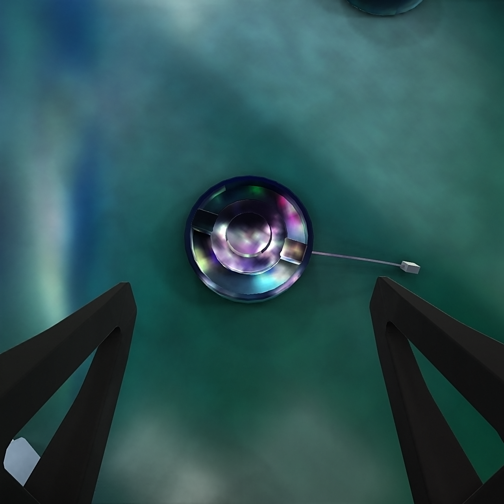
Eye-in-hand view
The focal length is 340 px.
Is the gripper more to the left than the point at 34,81 is?
No.

Please estimate how far the point at 34,81 lies ahead of the gripper tips along its pointing axis. Report lengths in inches.
Roughly 5.8in.

What is the fingertip distance to the point at 465,165? Report lengths in inches.
Roughly 6.4in.

How far must I translate sideways so my jaws align with the point at 278,107? Report lengths in inches.
0.6in right.

Would moving the gripper 8in in its pointing direction leave it still before the point at 278,107?
No.

